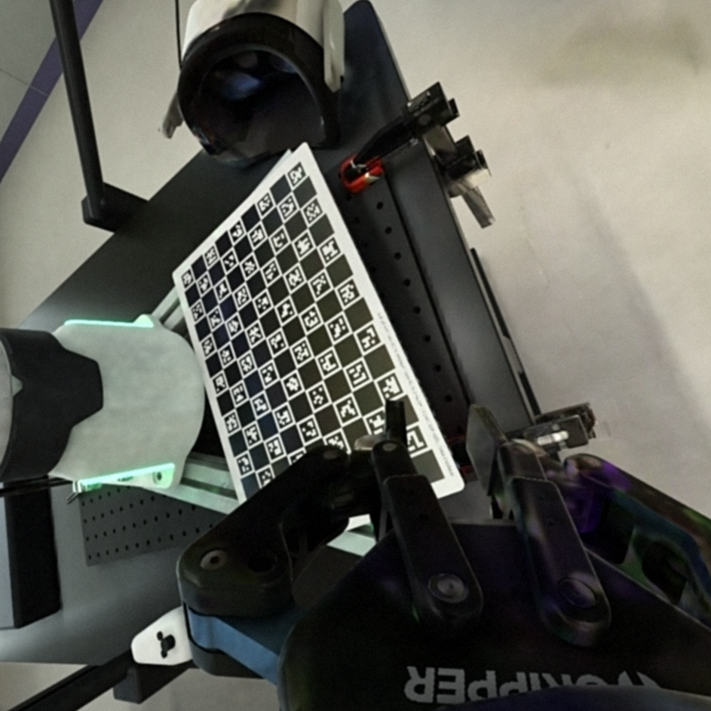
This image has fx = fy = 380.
1. Where along the depth axis is the vr headset seen at (245, 114), counting from the camera? Reply in plain English.
Close to 42.2 cm.
2. Where along the depth axis is point (190, 507), counting from the camera? Reply in plain English.
Close to 44.0 cm.
3. Where along the depth axis is point (339, 668), counting from the camera? Reply in plain English.
Close to 6.1 cm.
4. Where along the depth axis is point (84, 390), counting from the camera? Reply in plain English.
Close to 29.2 cm.
5. Where along the depth axis is point (555, 571), counting from the camera? Reply in plain English.
Close to 7.2 cm.
